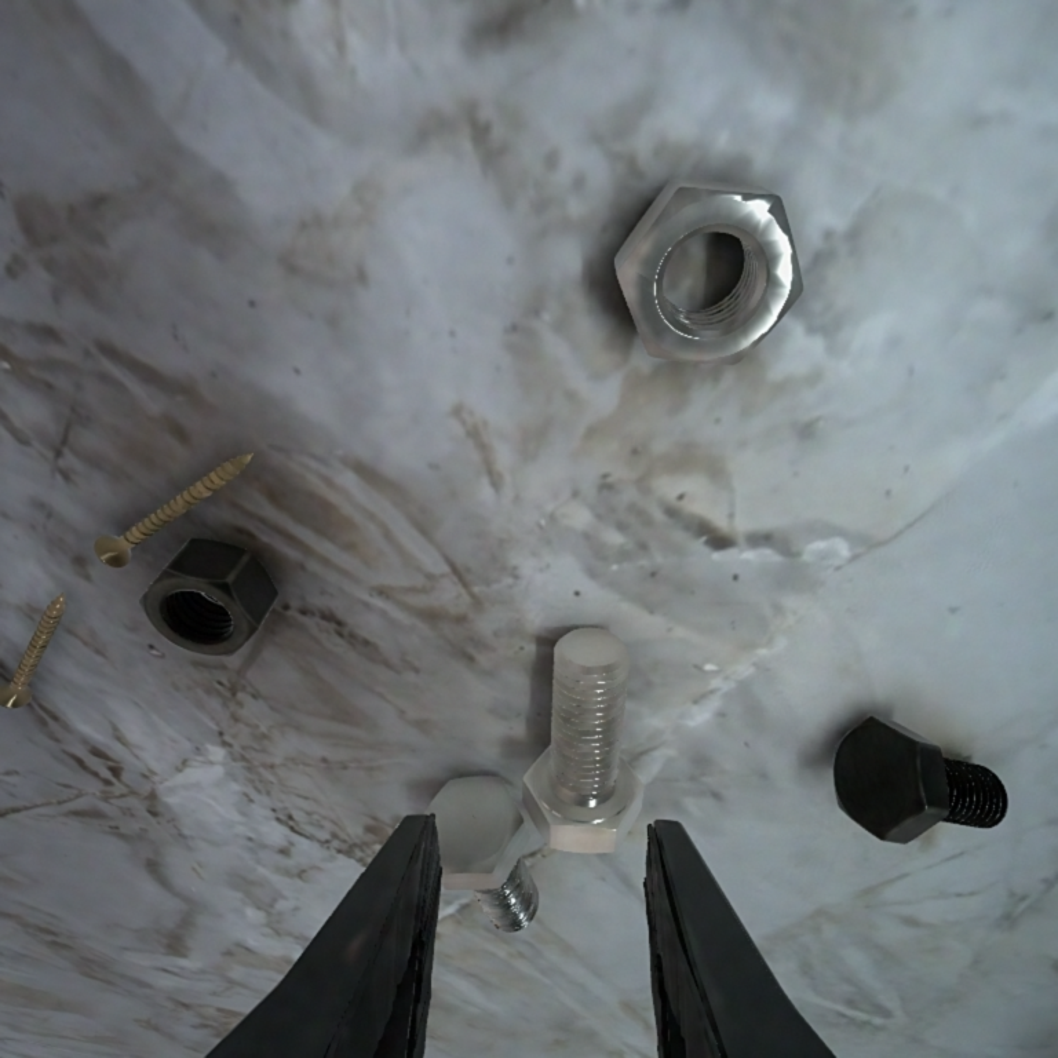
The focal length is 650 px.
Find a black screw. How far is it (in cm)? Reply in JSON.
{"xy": [925, 787], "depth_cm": 12.9}
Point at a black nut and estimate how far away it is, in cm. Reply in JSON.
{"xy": [174, 616], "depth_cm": 13.0}
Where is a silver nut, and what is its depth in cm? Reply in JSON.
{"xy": [711, 204], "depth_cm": 8.1}
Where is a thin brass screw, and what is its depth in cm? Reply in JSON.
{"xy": [109, 550], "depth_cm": 12.8}
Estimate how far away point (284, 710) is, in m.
0.16
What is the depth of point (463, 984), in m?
0.24
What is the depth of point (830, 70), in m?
0.08
